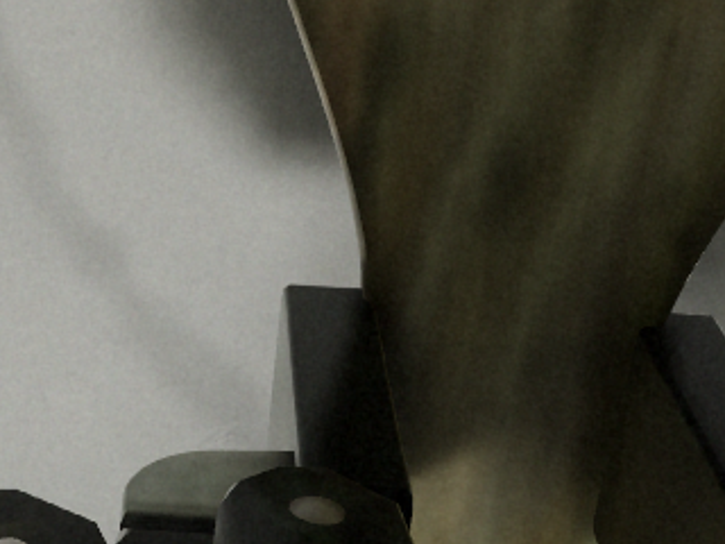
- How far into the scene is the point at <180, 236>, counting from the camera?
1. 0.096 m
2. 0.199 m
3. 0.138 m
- 2
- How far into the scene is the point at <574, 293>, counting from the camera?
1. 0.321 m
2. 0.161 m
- 2
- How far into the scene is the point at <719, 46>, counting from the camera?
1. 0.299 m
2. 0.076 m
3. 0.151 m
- 3
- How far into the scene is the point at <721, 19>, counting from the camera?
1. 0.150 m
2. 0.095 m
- 1
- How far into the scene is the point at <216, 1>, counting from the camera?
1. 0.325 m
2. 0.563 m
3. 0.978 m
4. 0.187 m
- 4
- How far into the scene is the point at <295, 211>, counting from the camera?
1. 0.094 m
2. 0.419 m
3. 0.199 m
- 3
